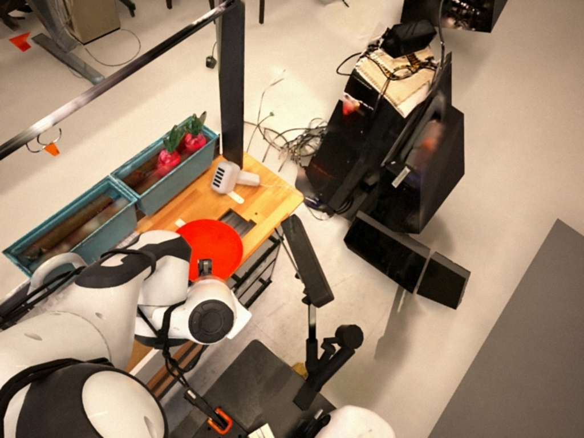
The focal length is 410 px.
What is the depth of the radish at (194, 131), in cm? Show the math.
True size: about 9.0 cm
Opposite edges: (194, 148), (195, 113)
Size in the image = sqrt((195 - 194)^2 + (148 - 113)^2) = 35 px
Distance = focal length * true size / size in the image = 410 * 9.0 / 35 = 105.4 cm
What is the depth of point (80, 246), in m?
0.848
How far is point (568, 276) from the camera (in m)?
1.872
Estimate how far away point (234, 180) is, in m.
1.128
